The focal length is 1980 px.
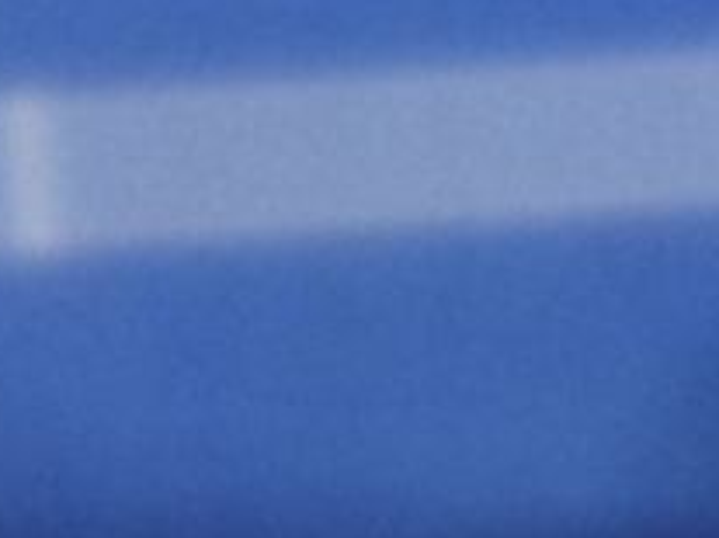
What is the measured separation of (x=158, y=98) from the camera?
10.7 cm

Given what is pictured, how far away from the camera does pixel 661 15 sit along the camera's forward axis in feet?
0.351

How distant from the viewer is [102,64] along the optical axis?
0.107 meters

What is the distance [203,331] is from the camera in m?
0.110

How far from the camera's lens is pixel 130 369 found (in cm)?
11.0

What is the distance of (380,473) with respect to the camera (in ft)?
0.366

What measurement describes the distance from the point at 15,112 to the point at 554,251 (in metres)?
0.030

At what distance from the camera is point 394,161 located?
108 mm

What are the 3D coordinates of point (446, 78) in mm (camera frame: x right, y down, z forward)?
(5, -10, 107)

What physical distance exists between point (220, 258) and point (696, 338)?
27mm

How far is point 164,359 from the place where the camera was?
110mm

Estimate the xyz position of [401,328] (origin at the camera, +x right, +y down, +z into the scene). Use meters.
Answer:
(0.002, 0.003, 0.110)

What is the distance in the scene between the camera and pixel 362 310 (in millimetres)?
110

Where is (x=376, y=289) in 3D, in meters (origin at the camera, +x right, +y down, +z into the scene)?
(0.001, 0.001, 0.110)
